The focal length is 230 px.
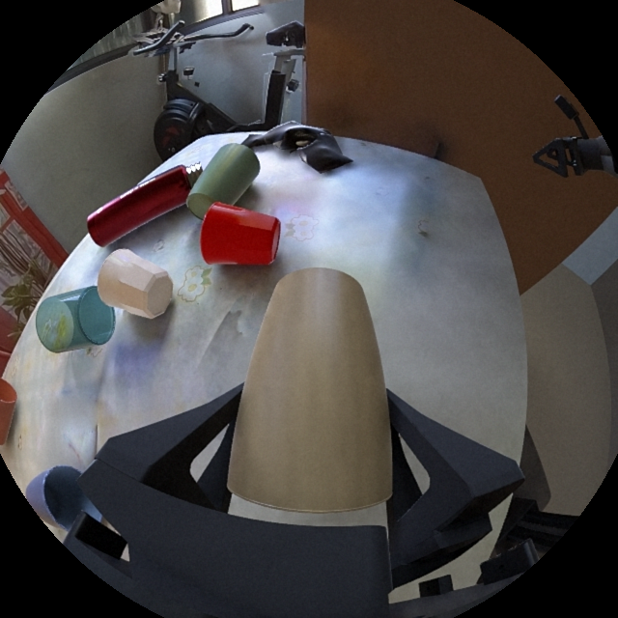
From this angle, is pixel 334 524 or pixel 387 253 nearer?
pixel 334 524

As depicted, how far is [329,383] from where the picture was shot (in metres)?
0.076

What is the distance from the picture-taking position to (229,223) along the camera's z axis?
190 millimetres

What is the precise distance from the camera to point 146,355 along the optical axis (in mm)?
189

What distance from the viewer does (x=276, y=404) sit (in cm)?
7.3

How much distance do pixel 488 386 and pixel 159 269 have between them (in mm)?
330

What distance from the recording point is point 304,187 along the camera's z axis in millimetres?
307

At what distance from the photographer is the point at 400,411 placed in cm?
7.8

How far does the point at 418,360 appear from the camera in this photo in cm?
18.4

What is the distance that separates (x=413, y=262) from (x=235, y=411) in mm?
228

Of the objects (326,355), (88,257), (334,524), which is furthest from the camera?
(88,257)

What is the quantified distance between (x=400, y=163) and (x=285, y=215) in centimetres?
26.4

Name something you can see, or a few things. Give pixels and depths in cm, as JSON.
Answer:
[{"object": "red cup", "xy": [236, 229], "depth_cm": 19.2}, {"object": "clear teal cup", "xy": [66, 311], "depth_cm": 14.2}, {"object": "green cup", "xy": [230, 164], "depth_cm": 24.4}, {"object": "red thermos bottle", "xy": [144, 209], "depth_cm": 25.4}, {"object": "beige cup", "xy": [296, 411], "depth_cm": 7.0}, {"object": "small white cup", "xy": [137, 288], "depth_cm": 16.9}]

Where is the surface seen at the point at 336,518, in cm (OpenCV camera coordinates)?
(2.0, 15.5, 12.5)

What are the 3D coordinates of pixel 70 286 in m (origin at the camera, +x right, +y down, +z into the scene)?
(-0.390, -0.037, 0.240)

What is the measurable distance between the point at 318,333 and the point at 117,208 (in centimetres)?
34.7

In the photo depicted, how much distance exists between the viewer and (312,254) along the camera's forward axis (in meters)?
0.242

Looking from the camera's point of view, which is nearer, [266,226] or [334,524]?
[334,524]
